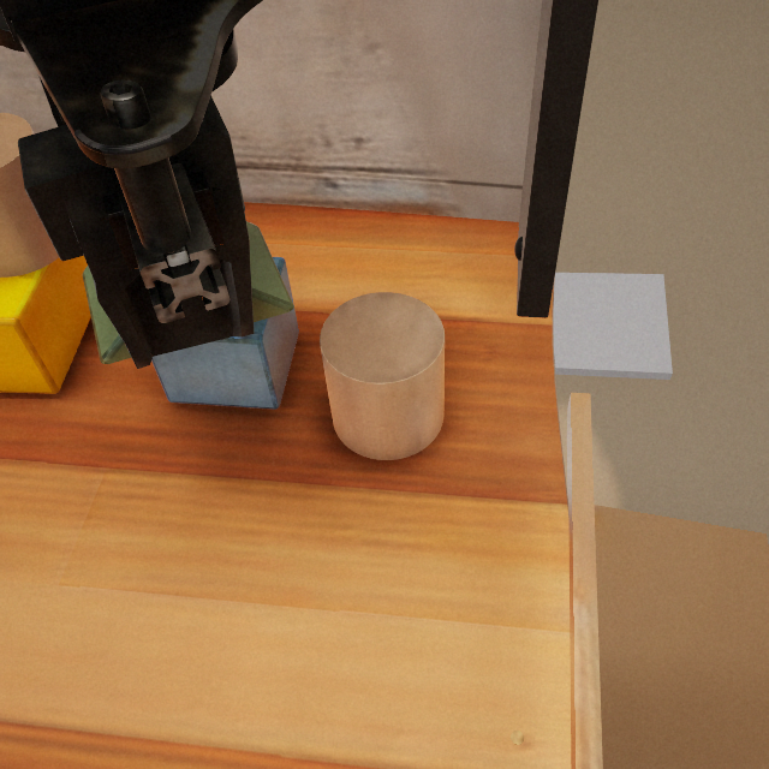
From the image, the width of the wooden cylinder at pixel (x=406, y=344) is estimated at 2.7 centimetres.
The overall length of the wooden cylinder at pixel (x=406, y=344) works out to 4.1 centimetres.
